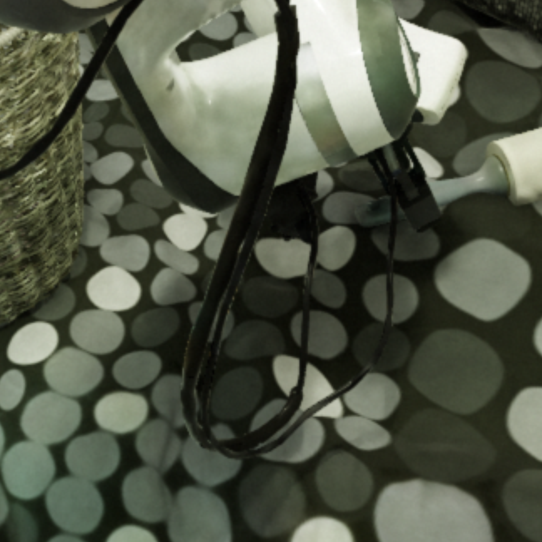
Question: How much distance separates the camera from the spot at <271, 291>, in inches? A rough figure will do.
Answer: roughly 41 inches

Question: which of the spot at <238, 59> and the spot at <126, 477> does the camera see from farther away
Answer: the spot at <126, 477>

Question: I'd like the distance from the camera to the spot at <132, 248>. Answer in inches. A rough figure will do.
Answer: roughly 42 inches

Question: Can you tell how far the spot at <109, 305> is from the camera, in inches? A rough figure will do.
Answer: roughly 41 inches

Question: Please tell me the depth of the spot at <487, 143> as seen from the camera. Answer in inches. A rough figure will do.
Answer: roughly 46 inches

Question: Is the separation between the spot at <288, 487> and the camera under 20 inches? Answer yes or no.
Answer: no

